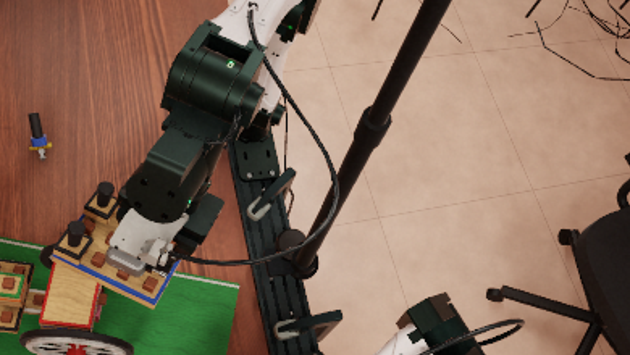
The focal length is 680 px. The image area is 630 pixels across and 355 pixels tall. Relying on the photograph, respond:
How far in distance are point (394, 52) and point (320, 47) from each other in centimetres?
28.8

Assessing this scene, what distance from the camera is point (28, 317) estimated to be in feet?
3.27

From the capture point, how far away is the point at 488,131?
98.27 inches

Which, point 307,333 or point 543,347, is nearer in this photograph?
point 307,333

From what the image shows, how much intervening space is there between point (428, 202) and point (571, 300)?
567 mm

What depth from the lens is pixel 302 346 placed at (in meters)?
1.05

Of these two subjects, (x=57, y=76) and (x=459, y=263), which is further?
(x=459, y=263)

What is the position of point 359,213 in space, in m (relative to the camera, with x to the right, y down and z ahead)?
(0.145, 0.119, 2.232)

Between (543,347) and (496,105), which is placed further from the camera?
(496,105)

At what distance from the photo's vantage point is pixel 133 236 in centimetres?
68.0

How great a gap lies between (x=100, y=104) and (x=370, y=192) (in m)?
1.24

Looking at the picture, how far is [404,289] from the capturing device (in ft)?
7.05

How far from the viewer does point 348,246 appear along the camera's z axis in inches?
85.55

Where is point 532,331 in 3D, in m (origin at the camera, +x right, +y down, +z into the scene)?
(0.694, 0.492, 2.180)

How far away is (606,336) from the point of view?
210.1 cm

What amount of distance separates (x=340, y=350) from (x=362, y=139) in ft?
4.68

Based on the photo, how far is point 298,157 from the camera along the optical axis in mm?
2276
